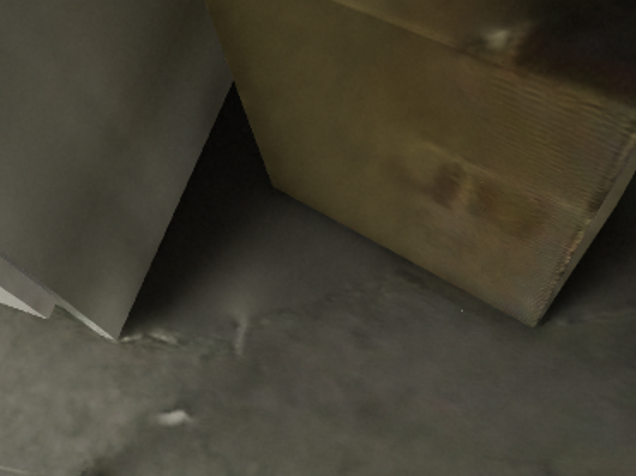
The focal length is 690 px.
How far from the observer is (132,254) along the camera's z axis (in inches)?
23.10

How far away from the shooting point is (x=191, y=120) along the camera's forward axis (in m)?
0.632

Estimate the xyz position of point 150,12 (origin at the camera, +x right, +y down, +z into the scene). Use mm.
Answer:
(-127, -170, 520)

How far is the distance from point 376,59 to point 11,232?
246 millimetres

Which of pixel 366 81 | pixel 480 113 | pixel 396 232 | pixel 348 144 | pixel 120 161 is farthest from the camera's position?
pixel 396 232

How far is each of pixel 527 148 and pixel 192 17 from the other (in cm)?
33.3

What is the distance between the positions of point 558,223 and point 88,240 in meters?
0.325

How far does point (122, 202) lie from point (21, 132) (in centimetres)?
14.5

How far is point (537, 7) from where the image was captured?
13.31 inches

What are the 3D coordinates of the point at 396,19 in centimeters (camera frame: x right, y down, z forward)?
(3.7, -10.5, 34.6)

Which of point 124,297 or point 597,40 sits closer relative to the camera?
point 597,40

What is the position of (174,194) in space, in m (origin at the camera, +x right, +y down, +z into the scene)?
(-0.134, -0.041, 0.635)

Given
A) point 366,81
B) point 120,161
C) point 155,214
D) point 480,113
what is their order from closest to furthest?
point 480,113, point 366,81, point 120,161, point 155,214

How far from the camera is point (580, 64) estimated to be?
0.323 meters

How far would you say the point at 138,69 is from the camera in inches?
20.58

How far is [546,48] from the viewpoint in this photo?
32.8 centimetres

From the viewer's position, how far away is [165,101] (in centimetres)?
57.7

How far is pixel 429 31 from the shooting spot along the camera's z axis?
34.1 cm

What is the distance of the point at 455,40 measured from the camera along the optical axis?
0.337 metres

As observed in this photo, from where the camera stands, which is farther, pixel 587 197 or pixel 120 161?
pixel 120 161

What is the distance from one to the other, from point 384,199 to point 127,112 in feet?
0.676

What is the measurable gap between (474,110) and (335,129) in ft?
0.416

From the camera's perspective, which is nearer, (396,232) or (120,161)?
(120,161)
